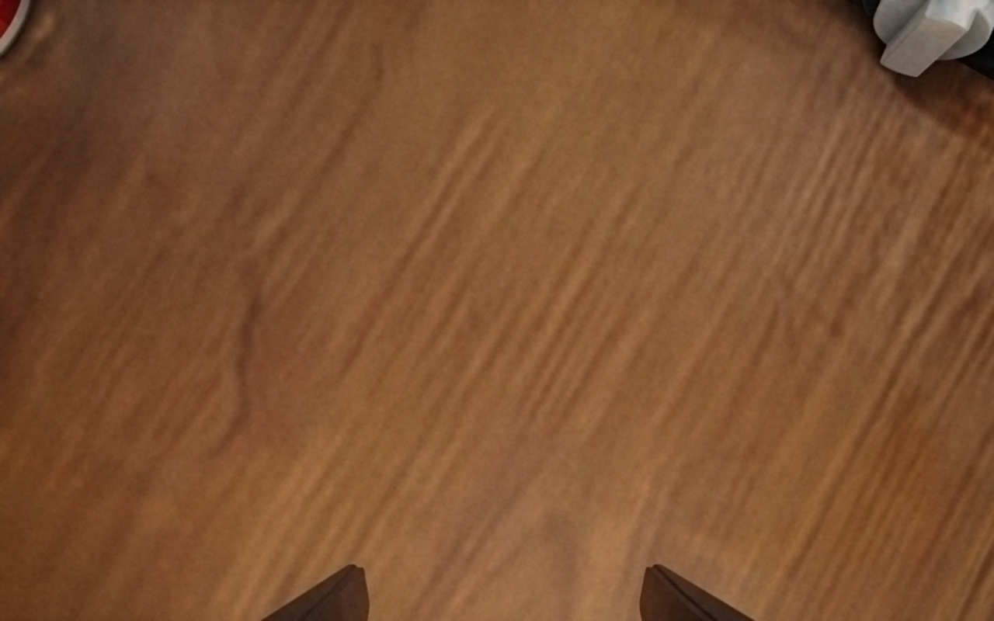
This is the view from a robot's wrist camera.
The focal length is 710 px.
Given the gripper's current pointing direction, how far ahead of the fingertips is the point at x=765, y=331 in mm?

The point at x=765, y=331: 80 millimetres.

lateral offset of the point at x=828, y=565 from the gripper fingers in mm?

88 millimetres right to line up with the point at x=828, y=565.

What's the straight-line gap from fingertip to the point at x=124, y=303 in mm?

Something like 118 millimetres.

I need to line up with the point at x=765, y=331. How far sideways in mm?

Roughly 71 millimetres right.

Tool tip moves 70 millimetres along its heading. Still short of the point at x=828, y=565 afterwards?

no

